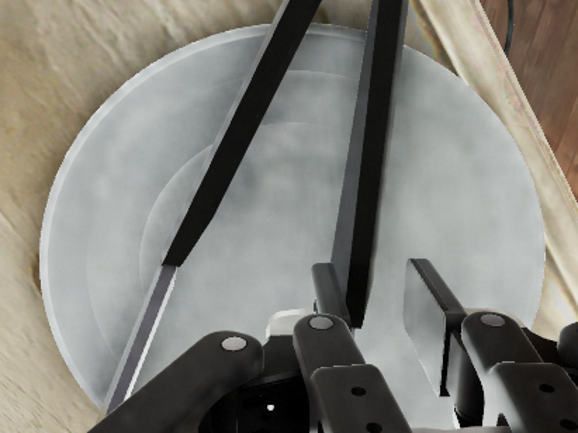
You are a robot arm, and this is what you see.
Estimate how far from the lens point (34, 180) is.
Around 0.198 m.
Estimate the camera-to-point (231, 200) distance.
Around 0.199 m.
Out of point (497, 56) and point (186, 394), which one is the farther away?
Point (497, 56).
